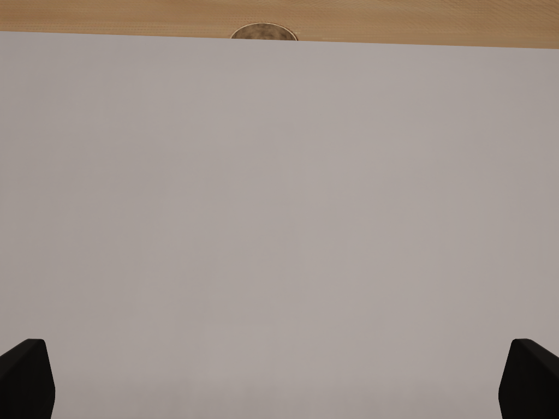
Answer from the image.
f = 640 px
The distance between the lens and the surface at 541,386 is 97mm.
Between the surface at 468,305 and the surface at 376,135, the one that lies farther from the camera is the surface at 376,135.
The surface at 182,213 appears at a camera distance of 327mm.
